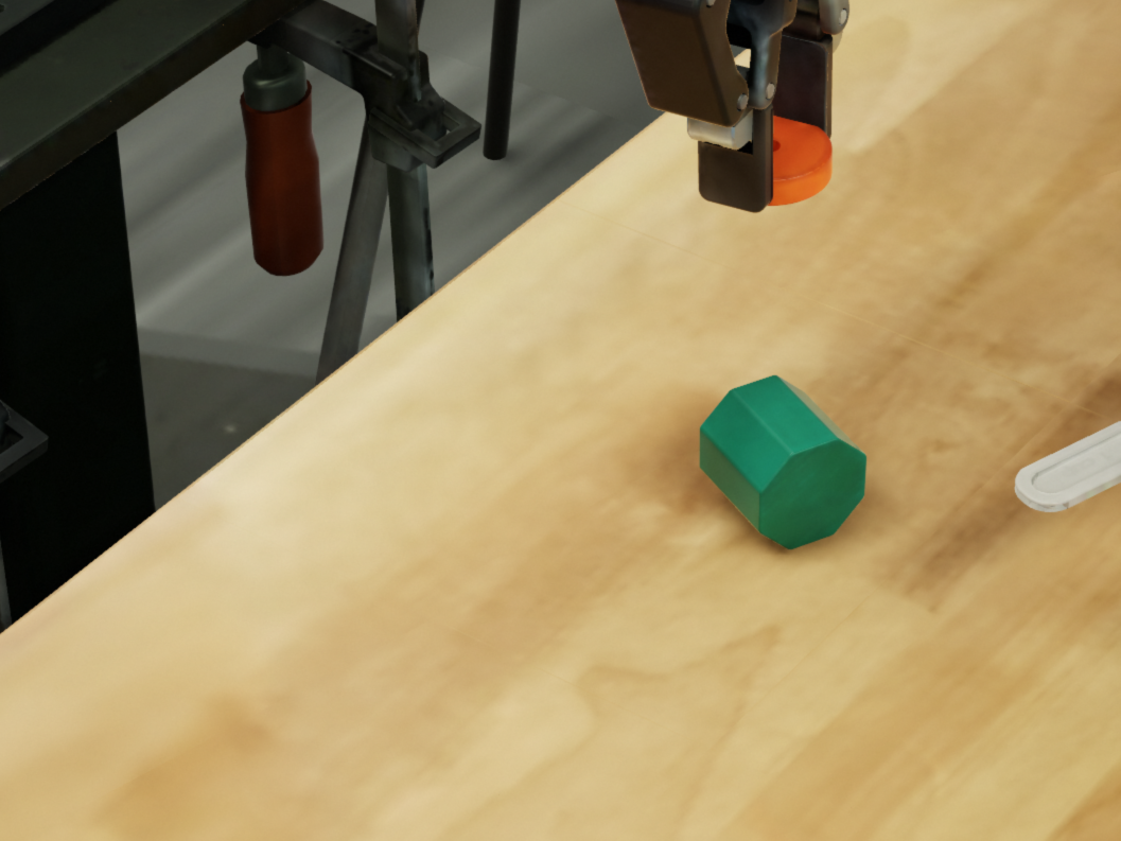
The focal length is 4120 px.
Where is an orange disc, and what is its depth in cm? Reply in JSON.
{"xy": [792, 185], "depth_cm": 122.8}
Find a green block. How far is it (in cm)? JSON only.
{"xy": [800, 482], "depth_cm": 124.2}
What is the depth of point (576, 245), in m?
1.393
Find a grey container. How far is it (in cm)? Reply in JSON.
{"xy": [1079, 468], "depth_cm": 119.7}
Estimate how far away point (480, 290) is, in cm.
137.4
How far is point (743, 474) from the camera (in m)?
1.244
